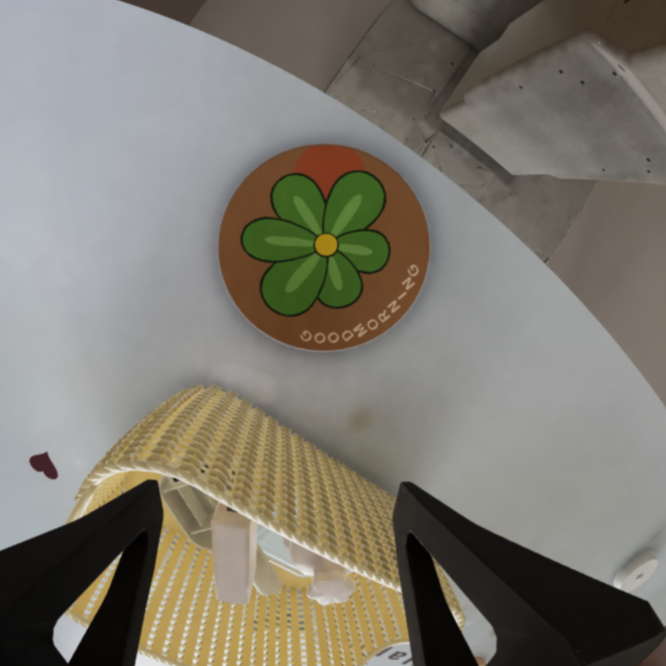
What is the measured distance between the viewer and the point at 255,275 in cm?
18.3

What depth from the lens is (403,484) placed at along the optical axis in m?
0.10

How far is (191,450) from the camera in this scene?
0.425 feet

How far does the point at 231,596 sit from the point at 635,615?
0.19 metres

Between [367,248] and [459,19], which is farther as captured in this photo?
[459,19]

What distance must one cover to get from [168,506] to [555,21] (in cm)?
49.9

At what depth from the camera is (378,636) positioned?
0.20m

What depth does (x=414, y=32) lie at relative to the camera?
556 millimetres

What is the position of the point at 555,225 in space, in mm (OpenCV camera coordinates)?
(414, -209, 679)

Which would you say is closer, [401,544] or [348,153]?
[401,544]

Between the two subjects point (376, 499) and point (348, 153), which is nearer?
point (348, 153)

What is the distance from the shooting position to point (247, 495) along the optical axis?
5.13 inches

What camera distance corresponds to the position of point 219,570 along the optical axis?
16.9cm

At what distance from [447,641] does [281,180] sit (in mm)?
176

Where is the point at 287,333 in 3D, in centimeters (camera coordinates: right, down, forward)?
(-2.1, 0.0, 19.3)

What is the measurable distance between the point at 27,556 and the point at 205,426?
0.10m

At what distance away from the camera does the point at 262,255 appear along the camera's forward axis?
0.593 ft

